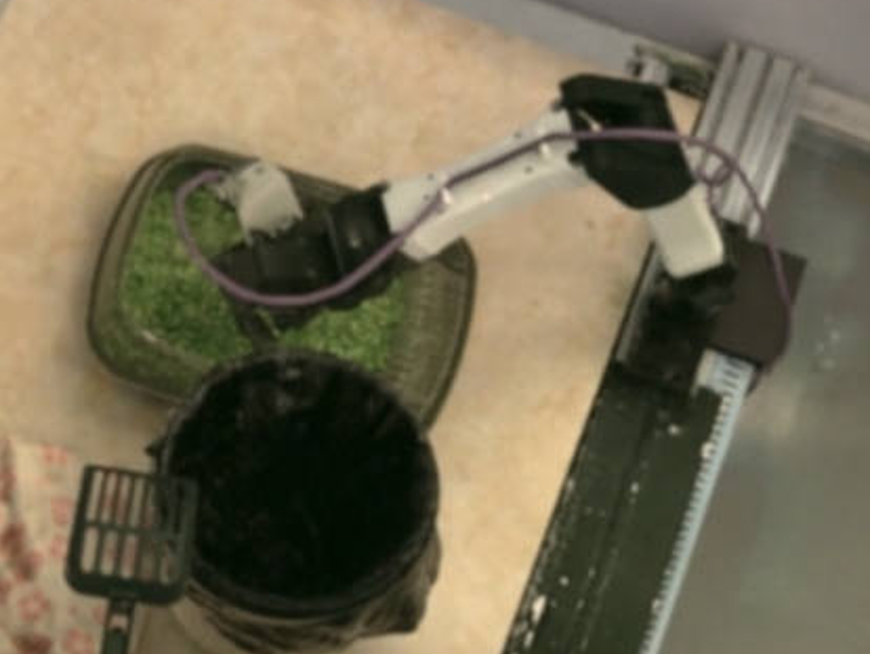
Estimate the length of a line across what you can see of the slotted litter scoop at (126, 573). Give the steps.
True size ≈ 9.9 cm
Endpoints: (65, 564), (189, 583)
Size in pixels = sqrt((189 - 65)^2 + (583 - 564)^2) = 125 px
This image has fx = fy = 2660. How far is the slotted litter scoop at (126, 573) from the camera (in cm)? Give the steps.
Distance from the camera = focal length * true size / size in pixels = 2660 * 9.9 / 125 = 210.7 cm
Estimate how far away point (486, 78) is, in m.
2.733
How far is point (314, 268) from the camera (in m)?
2.363
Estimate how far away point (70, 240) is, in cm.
264.6
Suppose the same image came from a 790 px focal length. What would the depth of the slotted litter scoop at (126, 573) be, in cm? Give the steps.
Distance from the camera = focal length * true size / size in pixels = 790 * 9.9 / 125 = 62.6 cm
